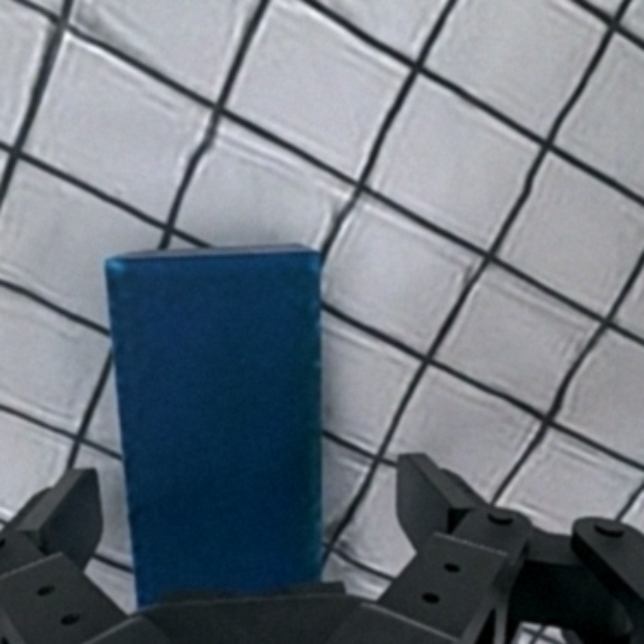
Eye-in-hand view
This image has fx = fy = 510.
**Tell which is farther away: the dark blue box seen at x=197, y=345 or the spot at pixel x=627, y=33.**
spot at pixel x=627, y=33

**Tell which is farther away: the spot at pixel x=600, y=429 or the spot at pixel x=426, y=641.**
spot at pixel x=600, y=429

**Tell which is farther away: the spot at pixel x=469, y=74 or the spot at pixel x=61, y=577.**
spot at pixel x=469, y=74

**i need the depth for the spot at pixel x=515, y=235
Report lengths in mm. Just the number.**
172

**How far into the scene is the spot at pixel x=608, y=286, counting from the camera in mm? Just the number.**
180

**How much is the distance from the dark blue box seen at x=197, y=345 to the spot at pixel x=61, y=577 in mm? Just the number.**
65

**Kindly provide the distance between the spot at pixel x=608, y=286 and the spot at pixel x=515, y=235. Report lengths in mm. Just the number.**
37

